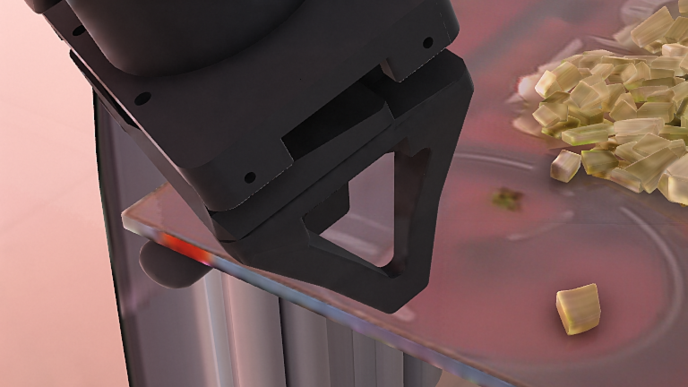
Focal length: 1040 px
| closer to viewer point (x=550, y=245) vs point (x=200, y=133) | point (x=200, y=133) |
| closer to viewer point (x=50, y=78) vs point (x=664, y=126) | point (x=664, y=126) |
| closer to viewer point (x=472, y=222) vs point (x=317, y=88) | point (x=317, y=88) |
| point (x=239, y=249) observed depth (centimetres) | 22 |
